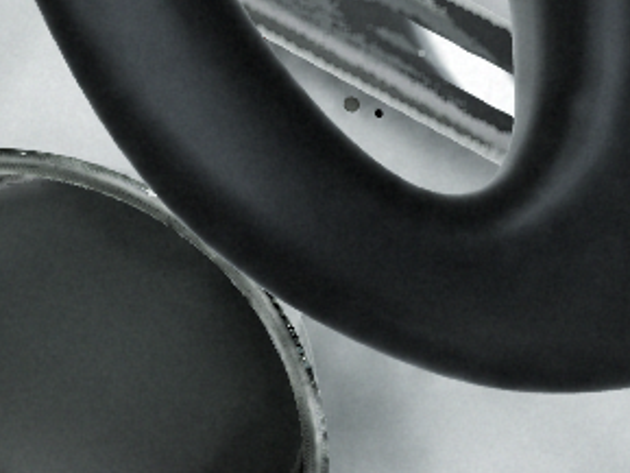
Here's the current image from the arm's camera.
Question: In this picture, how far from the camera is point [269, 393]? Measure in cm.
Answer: 17.1 centimetres.

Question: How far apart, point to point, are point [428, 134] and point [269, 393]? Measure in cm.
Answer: 5.8 centimetres.

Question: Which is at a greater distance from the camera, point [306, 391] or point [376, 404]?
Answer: Point [376, 404].

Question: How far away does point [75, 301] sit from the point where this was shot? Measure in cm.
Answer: 17.1 centimetres.

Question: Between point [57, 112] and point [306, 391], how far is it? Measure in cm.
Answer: 7.3 centimetres.

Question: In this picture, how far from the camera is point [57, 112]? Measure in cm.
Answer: 16.8 centimetres.

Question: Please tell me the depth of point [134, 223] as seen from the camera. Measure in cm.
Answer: 16.9 centimetres.

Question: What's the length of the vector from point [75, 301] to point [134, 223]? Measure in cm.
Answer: 1.9 centimetres.

